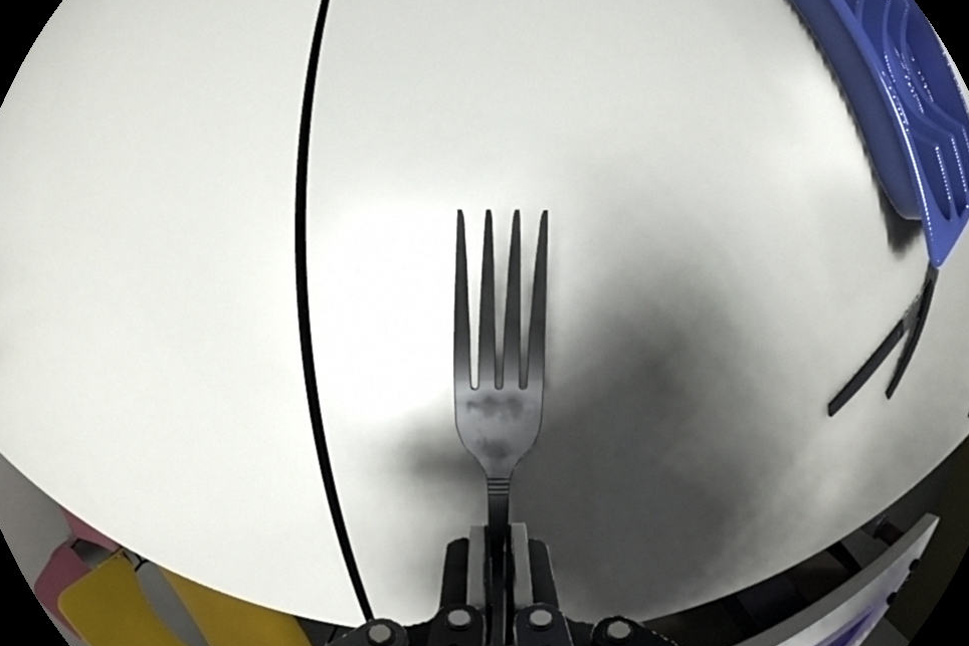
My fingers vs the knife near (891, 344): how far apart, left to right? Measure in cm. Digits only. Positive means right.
28.1

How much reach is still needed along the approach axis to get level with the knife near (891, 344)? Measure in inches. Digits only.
1.7

